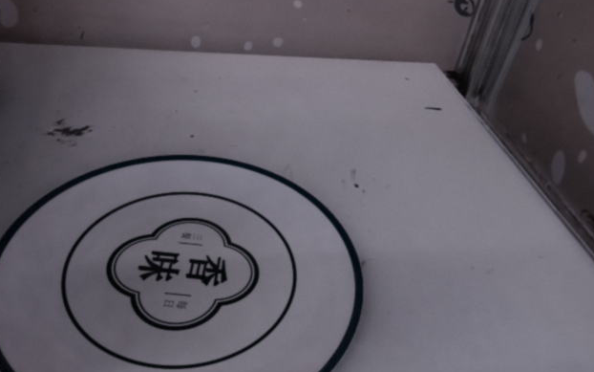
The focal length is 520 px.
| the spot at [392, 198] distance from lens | 35.4 cm |
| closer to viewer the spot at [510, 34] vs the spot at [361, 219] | the spot at [361, 219] |
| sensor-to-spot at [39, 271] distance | 25.6 cm |
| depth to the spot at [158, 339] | 23.9 cm |
